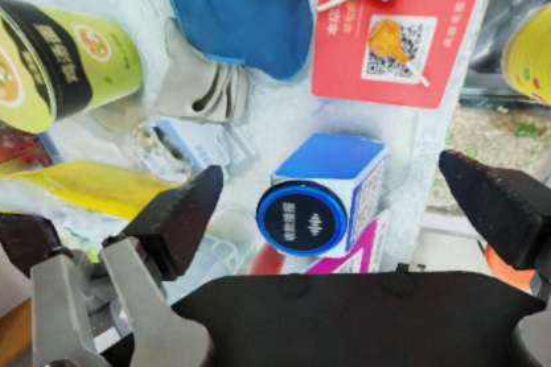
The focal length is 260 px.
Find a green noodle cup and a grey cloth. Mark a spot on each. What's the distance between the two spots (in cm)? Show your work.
Green noodle cup: pixel (95, 56), depth ≈ 24.1 cm
Grey cloth: pixel (184, 89), depth ≈ 24.3 cm
Difference in the image plane ≈ 8.7 cm
Depth difference = 24.3 − 24.1 = 0.2 cm
Straight-line distance = √(difference in the image plane² + depth difference²) = √(8.7² + 0.2²) = 8.7 cm
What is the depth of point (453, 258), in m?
1.353
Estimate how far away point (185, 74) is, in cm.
24.9
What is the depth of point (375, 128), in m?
0.261
